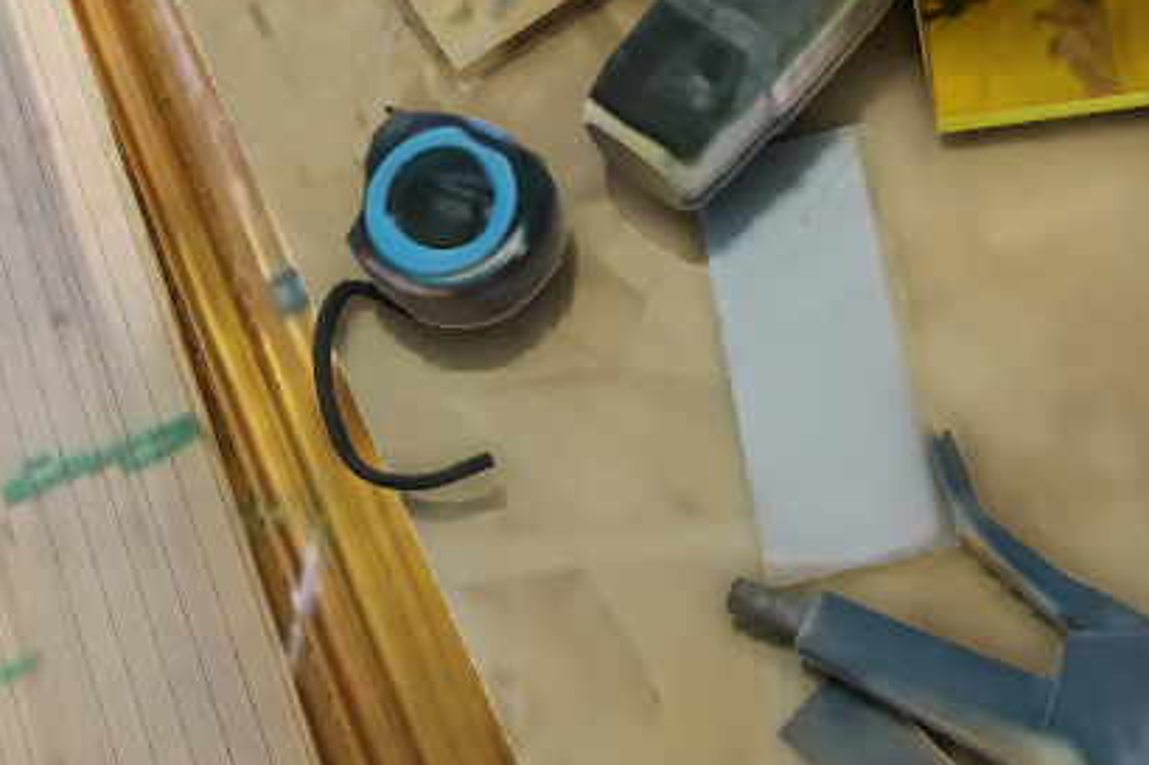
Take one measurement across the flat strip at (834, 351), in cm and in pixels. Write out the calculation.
True span ≈ 6.0 cm
Edges: (729, 376), (912, 334)
Apparent span = √((912 - 729)² + (376 - 334)²) = 188 px
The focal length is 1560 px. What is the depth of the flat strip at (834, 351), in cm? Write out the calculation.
Distance = focal length × true span / apparent span = 1560 × 6.0 / 188 = 49.8 cm
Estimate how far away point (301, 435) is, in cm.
131.0
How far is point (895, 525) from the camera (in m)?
0.484
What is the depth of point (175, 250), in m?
1.408
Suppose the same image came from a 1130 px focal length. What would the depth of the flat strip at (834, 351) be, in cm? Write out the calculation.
Distance = focal length × true span / apparent span = 1130 × 6.0 / 188 = 36.1 cm
